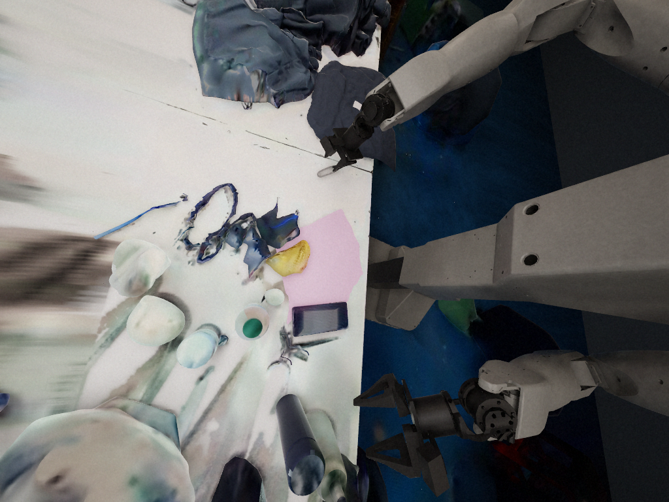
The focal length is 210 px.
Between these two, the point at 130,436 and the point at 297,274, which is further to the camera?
the point at 297,274

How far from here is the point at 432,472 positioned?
0.269 metres

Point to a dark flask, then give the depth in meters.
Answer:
(311, 475), 0.356 meters

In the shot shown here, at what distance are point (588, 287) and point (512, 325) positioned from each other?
68.86 inches

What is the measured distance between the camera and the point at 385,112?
496mm

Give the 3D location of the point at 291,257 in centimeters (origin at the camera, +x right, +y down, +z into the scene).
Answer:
(-12.2, 2.0, 59.9)

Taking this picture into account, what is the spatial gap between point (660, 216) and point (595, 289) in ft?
0.523

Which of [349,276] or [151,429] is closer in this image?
[151,429]

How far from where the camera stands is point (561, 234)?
40.1cm

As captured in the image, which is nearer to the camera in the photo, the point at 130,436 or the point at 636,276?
the point at 636,276

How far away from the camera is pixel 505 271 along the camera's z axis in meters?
0.484

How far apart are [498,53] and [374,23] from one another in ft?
2.138

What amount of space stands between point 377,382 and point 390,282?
65.5 centimetres

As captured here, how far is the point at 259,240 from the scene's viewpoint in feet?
1.846

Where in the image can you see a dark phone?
[311,322]

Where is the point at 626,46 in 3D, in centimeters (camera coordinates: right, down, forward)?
(56.2, -39.3, 40.4)

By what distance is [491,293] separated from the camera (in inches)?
24.00

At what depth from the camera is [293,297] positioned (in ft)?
2.002

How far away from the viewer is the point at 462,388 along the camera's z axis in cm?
38.8
